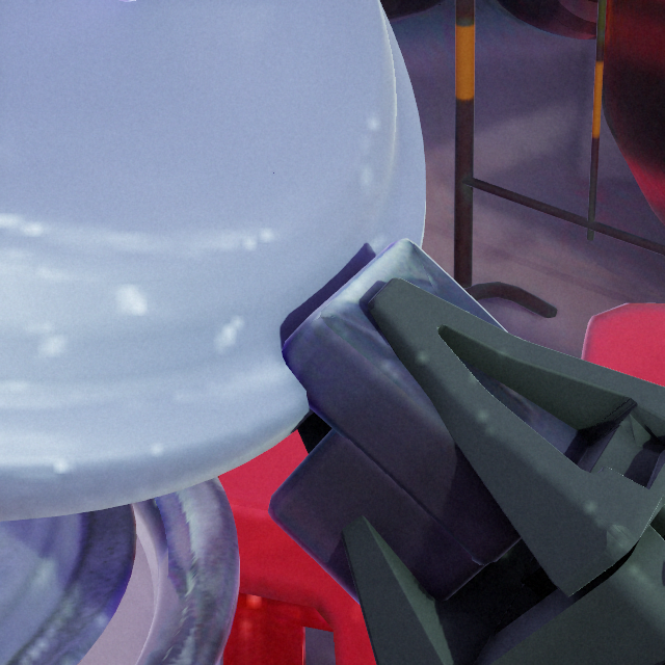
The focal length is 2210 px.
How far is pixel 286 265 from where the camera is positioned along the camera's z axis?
482 mm

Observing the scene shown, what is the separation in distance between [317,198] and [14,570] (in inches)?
5.34

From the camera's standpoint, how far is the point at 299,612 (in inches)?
91.69

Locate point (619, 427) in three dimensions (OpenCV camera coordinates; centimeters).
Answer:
(6.5, 2.1, 49.6)

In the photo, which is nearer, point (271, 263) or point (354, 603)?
point (271, 263)

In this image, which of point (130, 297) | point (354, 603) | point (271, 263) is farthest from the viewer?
point (354, 603)

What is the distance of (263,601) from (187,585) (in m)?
1.734

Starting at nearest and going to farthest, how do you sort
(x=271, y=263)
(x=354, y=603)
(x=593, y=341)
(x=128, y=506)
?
1. (x=271, y=263)
2. (x=128, y=506)
3. (x=354, y=603)
4. (x=593, y=341)

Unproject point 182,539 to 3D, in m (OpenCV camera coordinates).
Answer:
(-0.043, 0.060, 0.636)

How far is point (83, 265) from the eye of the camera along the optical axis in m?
0.430

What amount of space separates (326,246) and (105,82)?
0.066 metres

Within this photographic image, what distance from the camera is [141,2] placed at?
49.3 centimetres

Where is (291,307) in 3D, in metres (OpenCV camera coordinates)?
(-0.009, -0.006, 0.485)

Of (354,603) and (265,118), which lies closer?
(265,118)

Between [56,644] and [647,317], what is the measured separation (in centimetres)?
169.7

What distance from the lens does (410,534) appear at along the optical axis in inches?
19.19

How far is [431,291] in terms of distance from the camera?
0.506m

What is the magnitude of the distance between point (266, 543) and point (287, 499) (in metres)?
1.411

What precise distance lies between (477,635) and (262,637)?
188.9 cm

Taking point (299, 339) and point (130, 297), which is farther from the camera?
point (299, 339)

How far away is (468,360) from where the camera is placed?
0.495 metres

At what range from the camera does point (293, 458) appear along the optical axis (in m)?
1.966

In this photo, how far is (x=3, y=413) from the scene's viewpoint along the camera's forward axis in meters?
0.420
